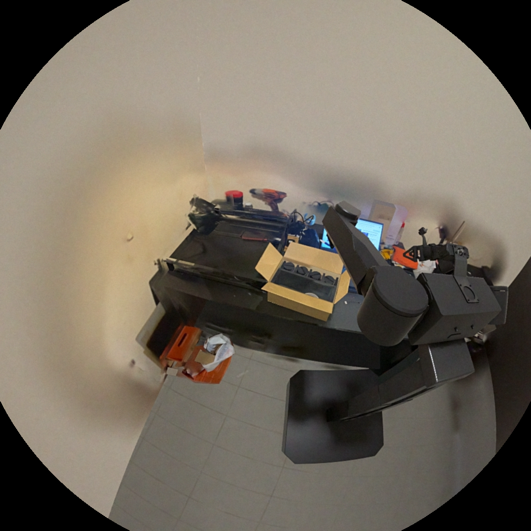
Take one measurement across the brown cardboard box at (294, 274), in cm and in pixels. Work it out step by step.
Real span ≈ 37.9 cm
Endpoints: (258, 262), (346, 292)
Span in the image = √((346 − 258)² + (292 − 262)²) = 93 px
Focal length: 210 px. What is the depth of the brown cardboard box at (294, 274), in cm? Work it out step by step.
Distance = focal length × real span ÷ span in the image = 210 × 37.9 ÷ 93 = 85.6 cm
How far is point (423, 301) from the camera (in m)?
0.286
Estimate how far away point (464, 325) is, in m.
0.287
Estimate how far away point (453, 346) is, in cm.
32.1
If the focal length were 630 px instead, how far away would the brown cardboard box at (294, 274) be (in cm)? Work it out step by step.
Distance = focal length × real span ÷ span in the image = 630 × 37.9 ÷ 93 = 256.7 cm
